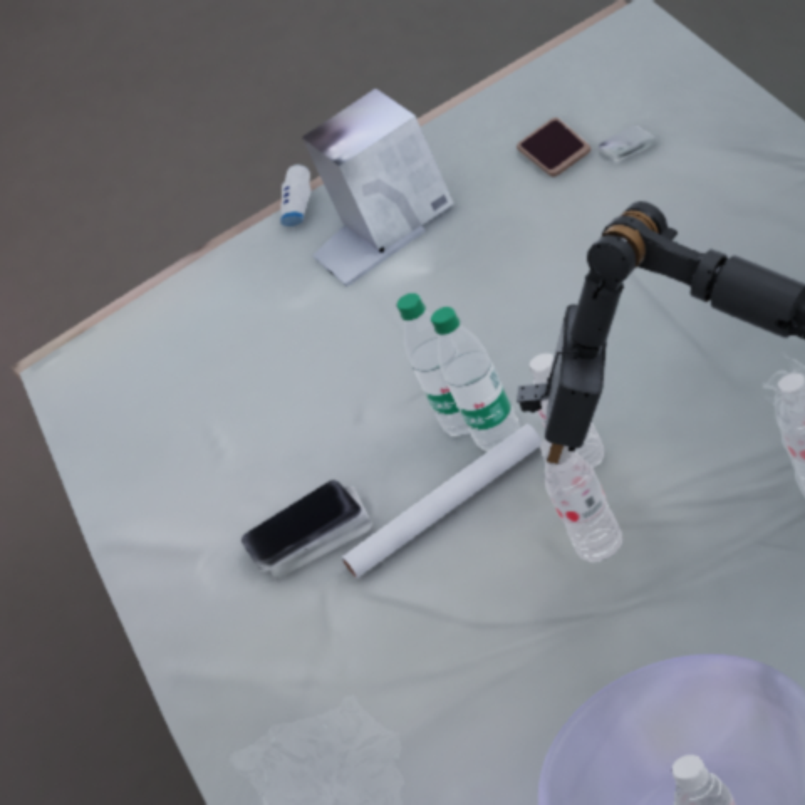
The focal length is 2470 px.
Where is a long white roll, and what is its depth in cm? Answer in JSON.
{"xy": [415, 525], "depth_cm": 318.7}
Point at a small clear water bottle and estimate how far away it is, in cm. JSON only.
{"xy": [569, 502], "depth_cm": 286.3}
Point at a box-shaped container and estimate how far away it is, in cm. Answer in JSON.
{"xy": [384, 207], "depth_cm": 366.7}
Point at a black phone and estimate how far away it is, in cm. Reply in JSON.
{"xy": [280, 540], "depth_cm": 325.7}
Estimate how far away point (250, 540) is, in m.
3.28
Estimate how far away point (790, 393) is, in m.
2.86
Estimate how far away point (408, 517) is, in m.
3.19
